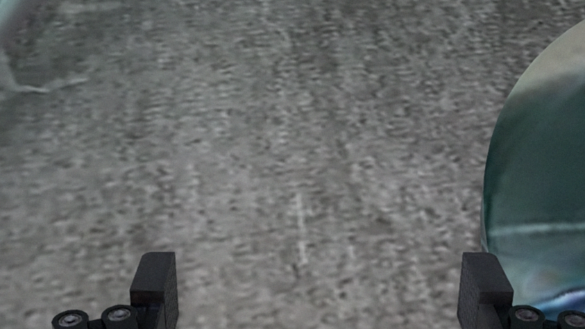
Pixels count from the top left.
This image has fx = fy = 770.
**Question:** How far away does pixel <461, 319> sit from the point where this was shot?
**Answer:** about 18.7 cm

**Question:** How far from the camera would you say pixel <162, 278> is?
**Answer:** about 17.5 cm

**Question:** So how far away from us is pixel <581, 255> in this picture?
**Answer:** about 18.8 cm

**Question:** Between pixel <534, 209> and pixel <162, 278>, how far is it?
**Answer:** about 9.5 cm

